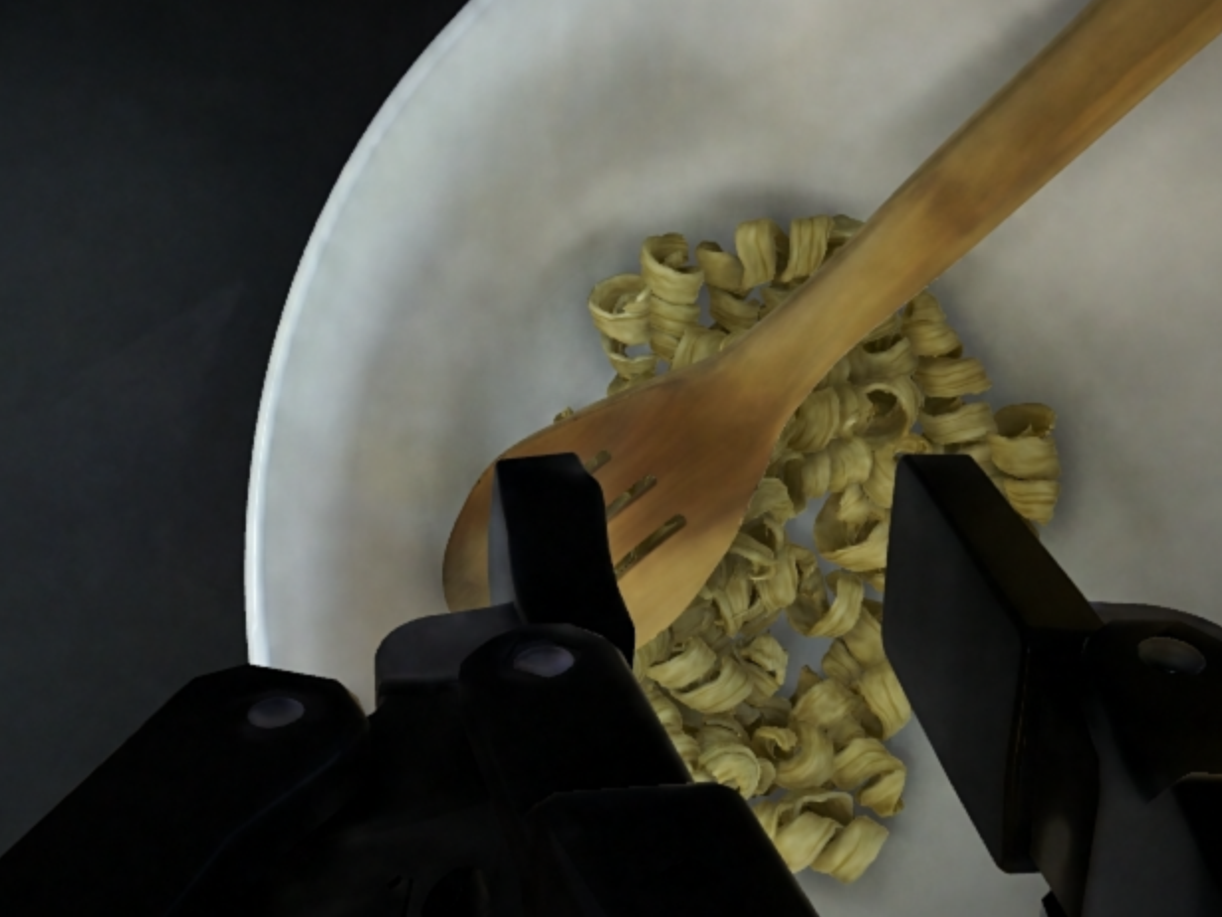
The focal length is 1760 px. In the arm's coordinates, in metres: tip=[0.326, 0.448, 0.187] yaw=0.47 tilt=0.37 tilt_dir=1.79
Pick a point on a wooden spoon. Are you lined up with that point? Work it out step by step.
Wooden spoon: pixel (683, 445)
Spot straight below the gripper: (409, 438)
Offset right in the image ≈ 0.063 m
Offset up in the image ≈ -0.002 m
Image right, in the arm's axes = (cos(yaw), sin(yaw)) = (cos(0.47), sin(0.47)) = (0.892, 0.453)
Image up, in the arm's axes = (-sin(yaw), cos(yaw)) = (-0.453, 0.892)
Move = offset right * image right + offset up * image up = 0.063 * (0.892, 0.453) + (-0.002) * (-0.453, 0.892) = (0.057, 0.027) m
New position = tip + move = (0.326, 0.448) + (0.057, 0.027) = (0.383, 0.475) m
Length of the move = sqrt(0.057^2 + 0.027^2) = 0.063 m
Lined up (within 0.02 m)? 0.063 >= 0.02, so no
